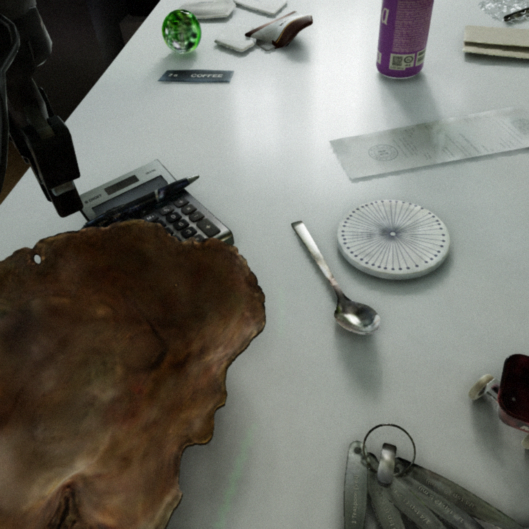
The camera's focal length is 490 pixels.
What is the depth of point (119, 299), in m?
0.410
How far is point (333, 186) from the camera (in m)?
0.533
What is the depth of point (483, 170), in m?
0.533
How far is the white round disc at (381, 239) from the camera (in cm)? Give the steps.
Real size ≈ 10.2 cm
Opposite edges: (336, 239), (449, 239)
Apparent size = 449 - 336 = 113 px
Distance from the camera = focal length · real size / apparent size = 490 · 10.2 / 113 = 44.2 cm
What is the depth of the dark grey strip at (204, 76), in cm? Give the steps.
Real size ≈ 10.9 cm
Opposite edges: (162, 76), (232, 76)
Apparent size = 232 - 162 = 70 px
Distance from the camera = focal length · real size / apparent size = 490 · 10.9 / 70 = 76.3 cm
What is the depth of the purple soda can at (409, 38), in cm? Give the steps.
Real size ≈ 6.5 cm
Opposite edges: (378, 36), (427, 40)
Apparent size = √((427 - 378)² + (40 - 36)²) = 49 px
Distance from the camera = focal length · real size / apparent size = 490 · 6.5 / 49 = 65.0 cm
